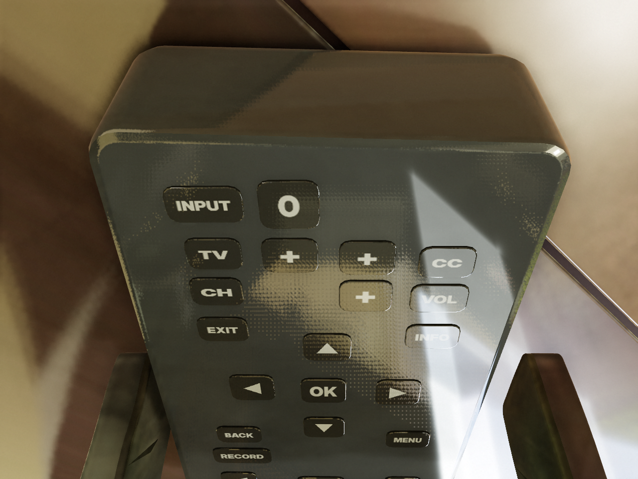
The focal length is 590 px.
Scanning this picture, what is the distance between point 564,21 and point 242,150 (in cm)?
5.3

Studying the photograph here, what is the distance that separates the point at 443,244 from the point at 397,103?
0.019 metres

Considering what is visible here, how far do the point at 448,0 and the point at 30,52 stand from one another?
0.061 metres

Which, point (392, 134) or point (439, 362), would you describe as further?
point (439, 362)

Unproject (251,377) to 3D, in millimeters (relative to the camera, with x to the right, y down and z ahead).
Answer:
(-11, 23, 97)

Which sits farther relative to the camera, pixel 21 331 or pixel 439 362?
pixel 21 331

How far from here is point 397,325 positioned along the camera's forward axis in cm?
8.8

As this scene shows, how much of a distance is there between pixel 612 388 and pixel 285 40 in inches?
4.57

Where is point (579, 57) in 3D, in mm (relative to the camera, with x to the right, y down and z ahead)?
(40, -28, 90)

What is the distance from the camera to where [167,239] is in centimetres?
7.7

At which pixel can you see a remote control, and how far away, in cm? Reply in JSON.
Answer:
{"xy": [299, 276], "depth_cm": 8.1}

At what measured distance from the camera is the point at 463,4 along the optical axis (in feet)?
0.274

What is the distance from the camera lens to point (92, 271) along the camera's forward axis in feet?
0.393

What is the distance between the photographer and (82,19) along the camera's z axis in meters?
0.084

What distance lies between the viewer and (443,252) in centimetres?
7.7

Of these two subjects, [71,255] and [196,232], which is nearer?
[196,232]

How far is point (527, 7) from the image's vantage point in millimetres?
85

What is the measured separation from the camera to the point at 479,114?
70 mm
